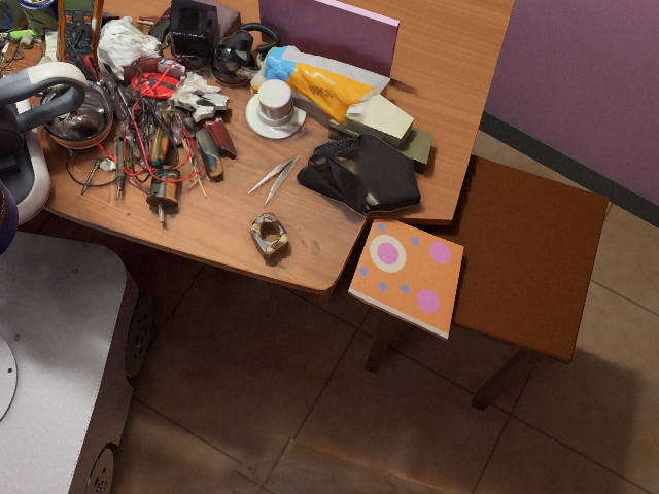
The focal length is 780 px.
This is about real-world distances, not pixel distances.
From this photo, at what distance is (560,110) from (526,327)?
0.809m

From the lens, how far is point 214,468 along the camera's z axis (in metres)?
1.736

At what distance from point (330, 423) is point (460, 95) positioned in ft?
2.722

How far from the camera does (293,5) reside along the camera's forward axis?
1.243m

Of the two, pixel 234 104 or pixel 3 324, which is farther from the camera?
pixel 3 324

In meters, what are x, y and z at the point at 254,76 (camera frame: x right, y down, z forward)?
(-0.124, -0.284, 1.302)

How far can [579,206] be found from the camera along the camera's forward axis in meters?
1.304

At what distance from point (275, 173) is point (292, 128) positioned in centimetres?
8.7

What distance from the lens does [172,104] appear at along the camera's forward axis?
1.271 metres

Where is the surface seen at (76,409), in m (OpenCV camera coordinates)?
(-0.474, 0.304, 1.466)

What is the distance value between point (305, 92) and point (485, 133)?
0.944 meters

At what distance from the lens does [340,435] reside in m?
1.772

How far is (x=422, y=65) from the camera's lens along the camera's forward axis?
1355mm

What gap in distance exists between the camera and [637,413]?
1.816m

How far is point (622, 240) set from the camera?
1.981m

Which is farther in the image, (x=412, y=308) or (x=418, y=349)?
(x=418, y=349)

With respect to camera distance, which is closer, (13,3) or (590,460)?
(13,3)
